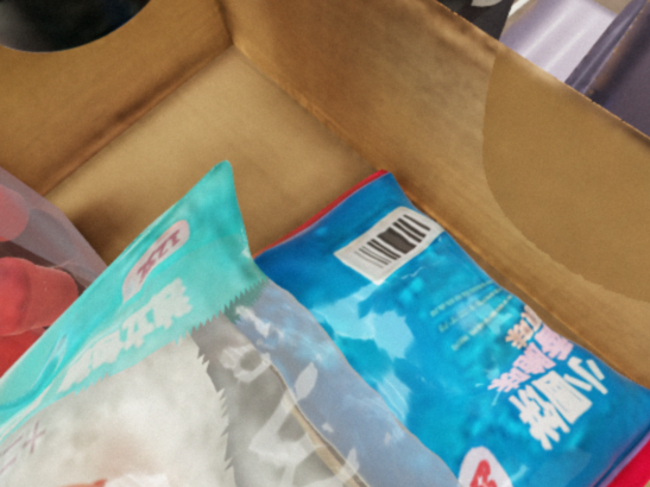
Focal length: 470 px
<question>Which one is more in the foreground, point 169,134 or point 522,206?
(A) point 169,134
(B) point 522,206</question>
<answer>B</answer>
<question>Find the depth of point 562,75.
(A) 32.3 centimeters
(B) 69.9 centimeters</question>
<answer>B</answer>
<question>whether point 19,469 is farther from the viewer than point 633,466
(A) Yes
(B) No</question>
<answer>B</answer>
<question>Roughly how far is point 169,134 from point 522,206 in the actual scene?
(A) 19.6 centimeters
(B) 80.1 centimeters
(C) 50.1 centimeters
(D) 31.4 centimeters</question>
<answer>A</answer>
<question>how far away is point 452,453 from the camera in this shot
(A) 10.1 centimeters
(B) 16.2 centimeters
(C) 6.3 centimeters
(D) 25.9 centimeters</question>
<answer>B</answer>
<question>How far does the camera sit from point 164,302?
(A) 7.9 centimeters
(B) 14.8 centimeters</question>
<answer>B</answer>
